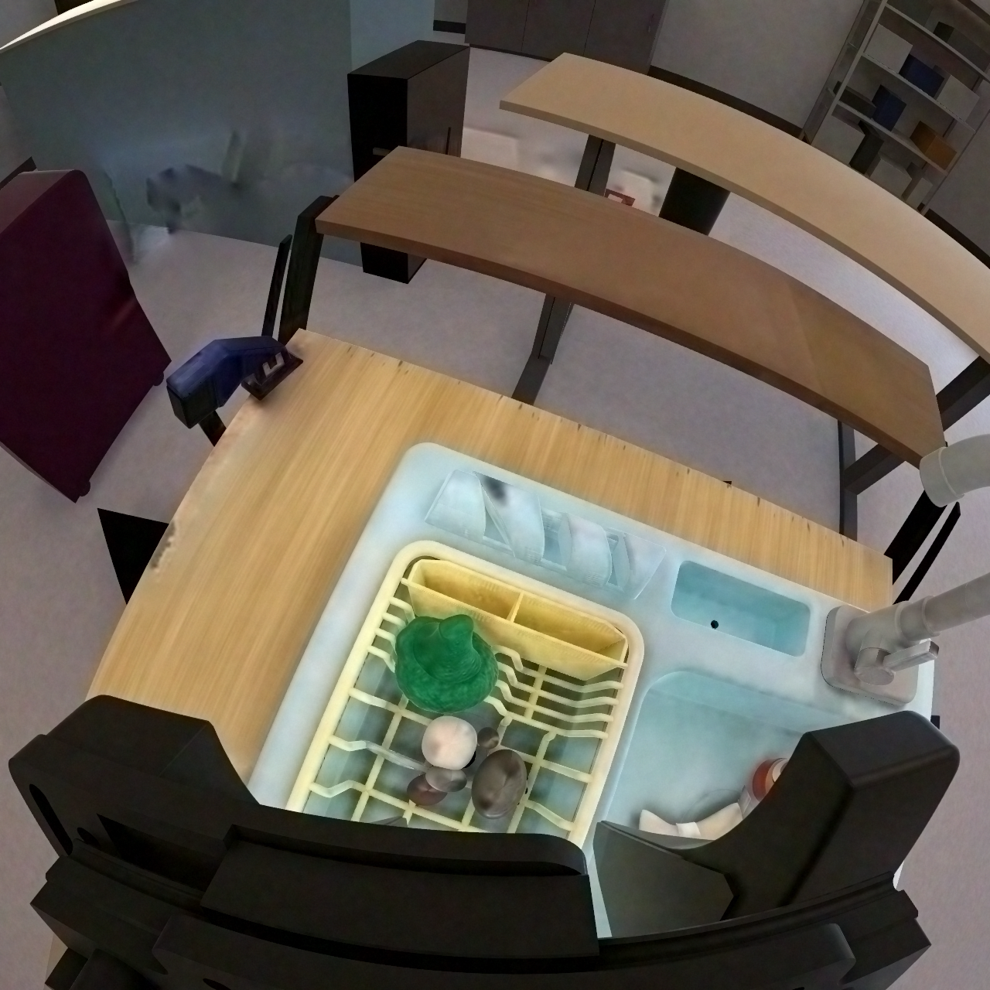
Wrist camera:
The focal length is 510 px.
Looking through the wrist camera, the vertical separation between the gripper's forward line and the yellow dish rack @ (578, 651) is six millimetres up.
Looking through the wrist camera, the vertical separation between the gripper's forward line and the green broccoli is four millimetres up.
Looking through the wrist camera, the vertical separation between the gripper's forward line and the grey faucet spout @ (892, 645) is five millimetres up.
